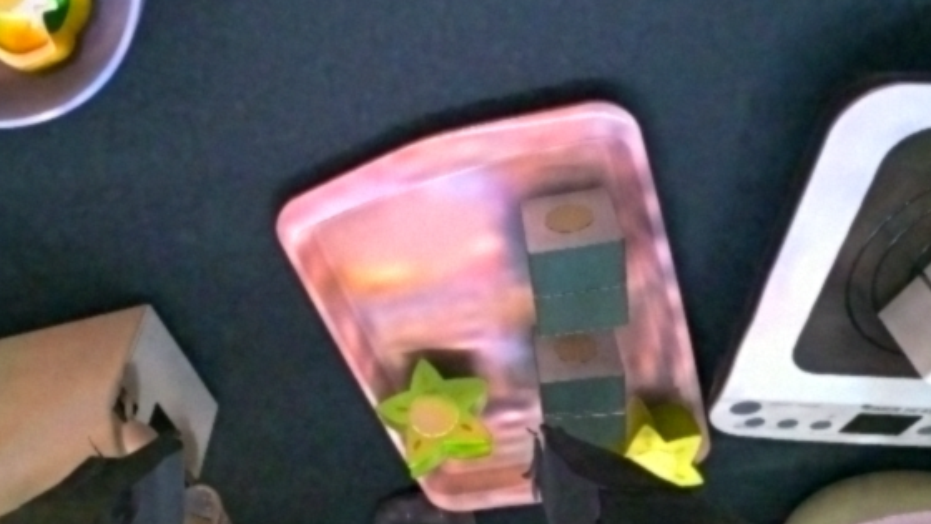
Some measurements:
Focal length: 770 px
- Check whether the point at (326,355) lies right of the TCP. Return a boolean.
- false
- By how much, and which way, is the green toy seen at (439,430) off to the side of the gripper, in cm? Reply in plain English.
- Should be 3.1cm right.
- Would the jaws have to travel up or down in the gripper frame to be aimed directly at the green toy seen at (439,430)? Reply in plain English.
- It's down.
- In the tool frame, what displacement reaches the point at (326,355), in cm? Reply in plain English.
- In the end effector's own frame, reaching the point at (326,355) takes a move of 2.2cm left, 11.8cm down and 21.8cm forward.
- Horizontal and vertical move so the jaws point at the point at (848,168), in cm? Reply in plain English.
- Shift 16.4cm right and 0.1cm up.
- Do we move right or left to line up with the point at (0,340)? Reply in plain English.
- I'd say left.
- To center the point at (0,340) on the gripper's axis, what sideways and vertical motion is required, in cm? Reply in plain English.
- It's 18.0cm left and 11.0cm down in the gripper's frame.
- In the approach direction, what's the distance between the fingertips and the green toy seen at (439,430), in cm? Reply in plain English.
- Close to 17.4cm.
